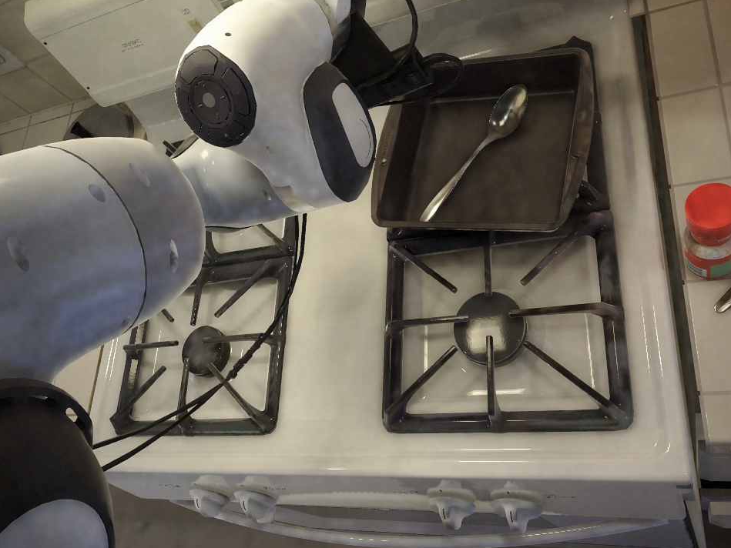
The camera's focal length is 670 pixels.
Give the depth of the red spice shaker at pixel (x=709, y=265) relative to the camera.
63.3 cm
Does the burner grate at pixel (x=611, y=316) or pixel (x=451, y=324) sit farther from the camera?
Pixel (x=451, y=324)
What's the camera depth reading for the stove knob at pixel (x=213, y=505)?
88.2 cm
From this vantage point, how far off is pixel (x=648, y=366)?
66.0 cm
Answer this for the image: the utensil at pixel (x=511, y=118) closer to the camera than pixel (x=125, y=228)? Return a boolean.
False
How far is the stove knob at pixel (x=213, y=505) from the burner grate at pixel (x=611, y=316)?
55.5 cm
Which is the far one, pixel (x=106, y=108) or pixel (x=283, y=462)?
Pixel (x=106, y=108)
